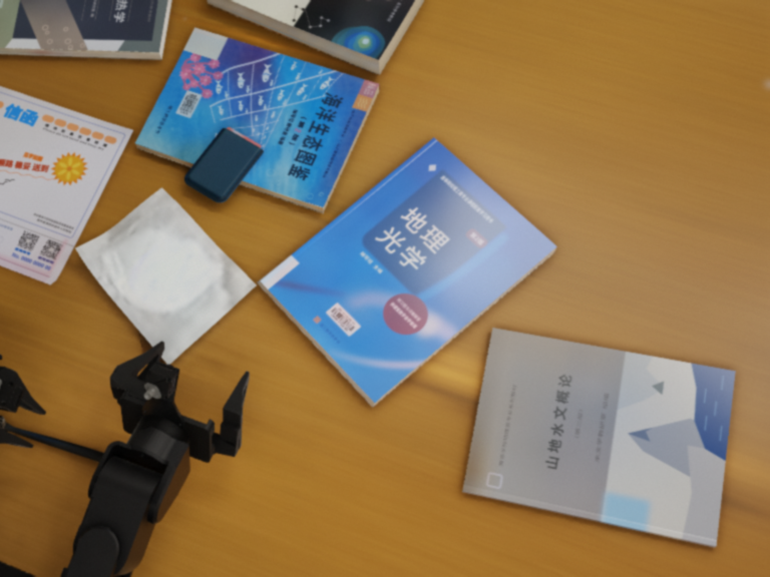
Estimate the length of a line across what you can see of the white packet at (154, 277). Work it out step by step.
Physical span ≈ 14.1 cm
Opposite edges: (120, 308), (205, 232)
Apparent span = sqrt((205 - 120)^2 + (308 - 232)^2) = 114 px
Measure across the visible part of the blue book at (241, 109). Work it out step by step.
Physical span ≈ 26.0 cm
Opposite edges: (166, 83), (352, 149)
Apparent span = sqrt((352 - 166)^2 + (149 - 83)^2) = 197 px
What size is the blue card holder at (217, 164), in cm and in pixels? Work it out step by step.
Physical span ≈ 9.3 cm
Opposite edges: (201, 193), (245, 136)
Apparent span = sqrt((245 - 201)^2 + (193 - 136)^2) = 72 px
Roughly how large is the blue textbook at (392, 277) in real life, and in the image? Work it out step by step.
Physical span ≈ 28.6 cm
Opposite edges: (314, 344), (495, 191)
Apparent span = sqrt((495 - 314)^2 + (344 - 191)^2) = 237 px
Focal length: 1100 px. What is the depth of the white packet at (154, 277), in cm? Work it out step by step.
Distance from the camera = focal length * physical span / apparent span = 1100 * 14.1 / 114 = 136.1 cm
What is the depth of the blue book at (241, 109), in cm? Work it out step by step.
Distance from the camera = focal length * physical span / apparent span = 1100 * 26.0 / 197 = 145.2 cm
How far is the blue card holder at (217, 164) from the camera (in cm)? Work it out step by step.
Distance from the camera = focal length * physical span / apparent span = 1100 * 9.3 / 72 = 142.1 cm
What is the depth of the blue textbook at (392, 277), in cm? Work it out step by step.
Distance from the camera = focal length * physical span / apparent span = 1100 * 28.6 / 237 = 132.7 cm
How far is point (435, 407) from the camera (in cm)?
123.5
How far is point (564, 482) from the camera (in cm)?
118.0
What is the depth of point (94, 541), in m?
1.06
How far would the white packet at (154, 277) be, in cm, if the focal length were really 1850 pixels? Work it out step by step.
Distance from the camera = focal length * physical span / apparent span = 1850 * 14.1 / 114 = 228.8 cm
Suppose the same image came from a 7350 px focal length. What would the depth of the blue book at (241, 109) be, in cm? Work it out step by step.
Distance from the camera = focal length * physical span / apparent span = 7350 * 26.0 / 197 = 970.1 cm
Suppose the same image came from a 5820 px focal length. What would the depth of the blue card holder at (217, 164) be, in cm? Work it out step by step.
Distance from the camera = focal length * physical span / apparent span = 5820 * 9.3 / 72 = 751.8 cm
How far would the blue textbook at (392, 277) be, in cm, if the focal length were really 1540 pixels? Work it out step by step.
Distance from the camera = focal length * physical span / apparent span = 1540 * 28.6 / 237 = 185.8 cm
